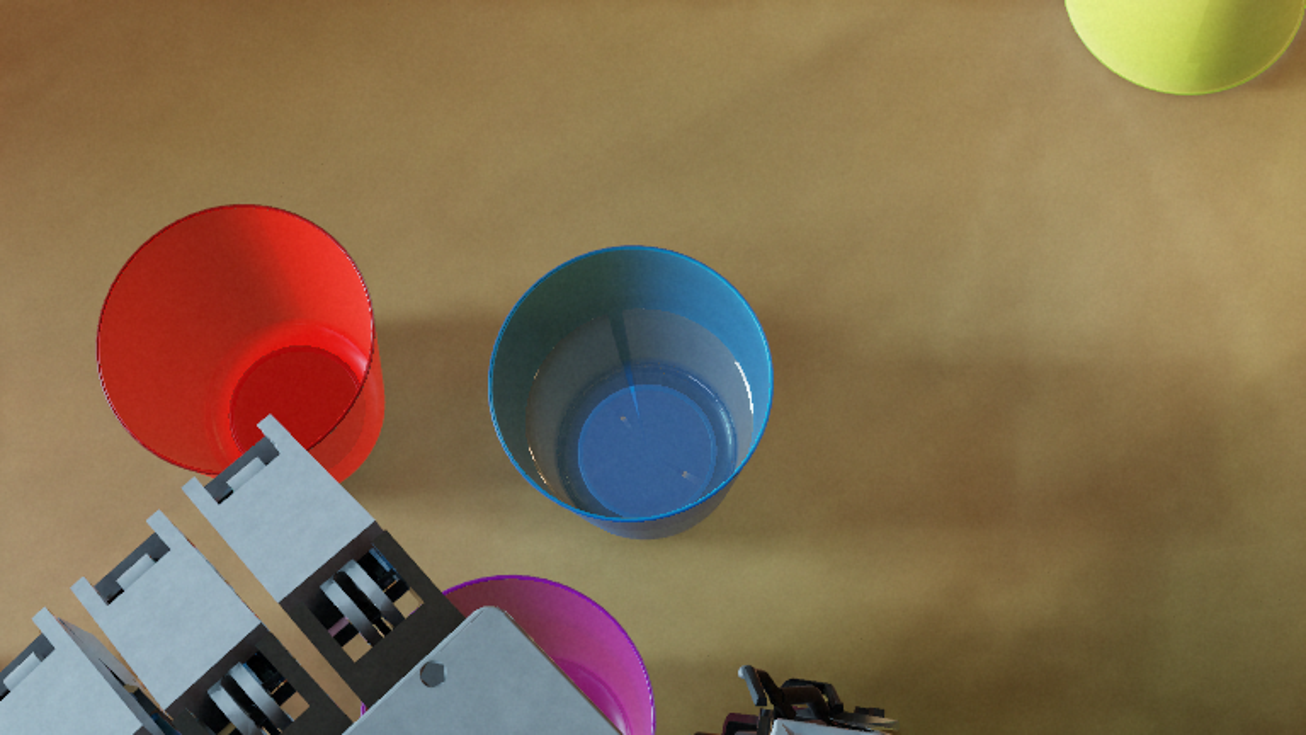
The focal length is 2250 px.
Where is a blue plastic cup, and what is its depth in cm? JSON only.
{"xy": [653, 356], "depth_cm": 65.6}
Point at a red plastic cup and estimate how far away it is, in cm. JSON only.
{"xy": [210, 279], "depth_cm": 66.5}
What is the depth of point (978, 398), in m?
0.692
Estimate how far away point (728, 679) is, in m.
0.673
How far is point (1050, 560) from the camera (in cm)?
67.7
